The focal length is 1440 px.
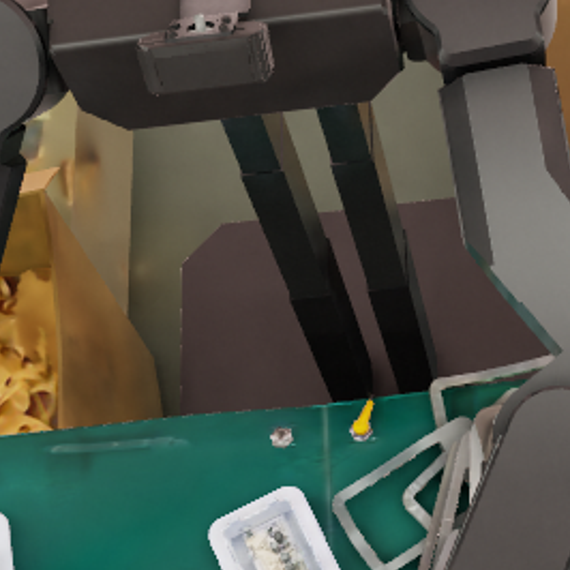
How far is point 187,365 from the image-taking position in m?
2.12

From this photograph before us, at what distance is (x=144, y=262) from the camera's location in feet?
8.29

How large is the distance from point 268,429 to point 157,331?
3.182 ft

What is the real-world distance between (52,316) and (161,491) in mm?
664

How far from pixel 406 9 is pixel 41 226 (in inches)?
40.96

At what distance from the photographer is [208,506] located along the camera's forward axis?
148.1cm

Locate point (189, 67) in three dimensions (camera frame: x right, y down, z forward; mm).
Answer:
(-67, -154, 1052)

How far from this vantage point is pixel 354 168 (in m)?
1.50

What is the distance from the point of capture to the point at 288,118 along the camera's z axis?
2615 millimetres

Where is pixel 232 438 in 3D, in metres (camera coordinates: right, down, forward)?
(-0.055, 0.160, 1.513)

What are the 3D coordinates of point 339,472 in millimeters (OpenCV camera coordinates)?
(55, 192, 1469)

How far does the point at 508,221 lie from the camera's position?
1.07 metres

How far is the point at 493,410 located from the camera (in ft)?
4.68

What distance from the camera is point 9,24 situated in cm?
115.3

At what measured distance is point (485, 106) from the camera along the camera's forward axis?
109.2 cm
